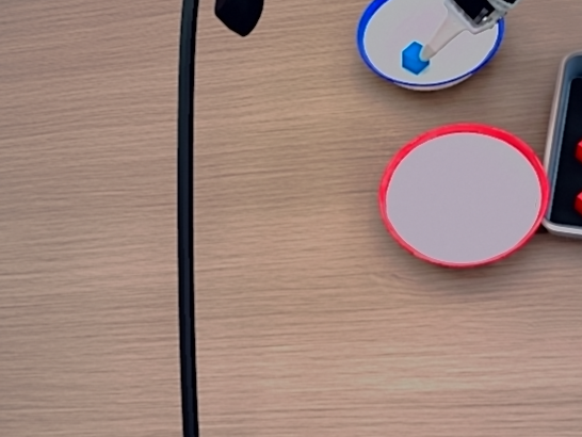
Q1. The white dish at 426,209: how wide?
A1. 14.1 cm

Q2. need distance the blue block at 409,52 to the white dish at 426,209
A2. 16.5 cm

